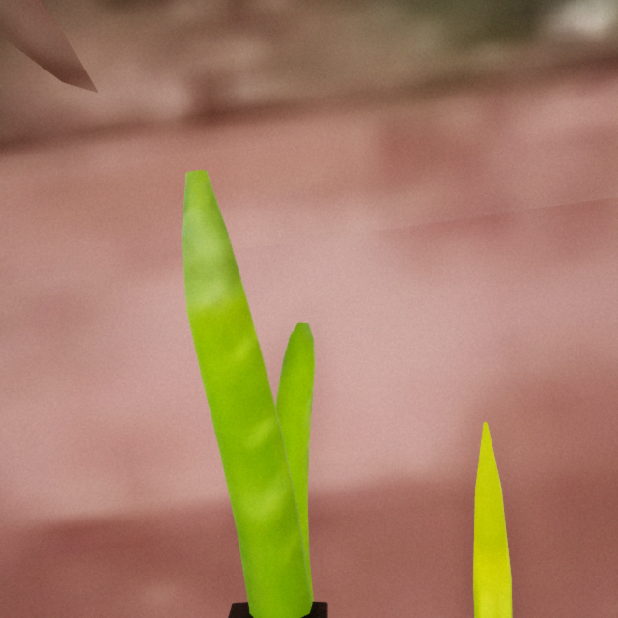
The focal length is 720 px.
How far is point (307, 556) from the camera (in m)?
0.223
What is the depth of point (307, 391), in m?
0.218
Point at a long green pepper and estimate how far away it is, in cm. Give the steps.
Pixel: (261, 542)
Edges: (207, 402), (271, 389)
Size in pixels = √((271 − 207)² + (402 − 389)²) = 65 px
Real size ≈ 1.2 cm
Distance from the camera = focal length × real size / size in pixels = 720 × 1.2 / 65 = 13.3 cm
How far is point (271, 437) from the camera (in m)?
0.137
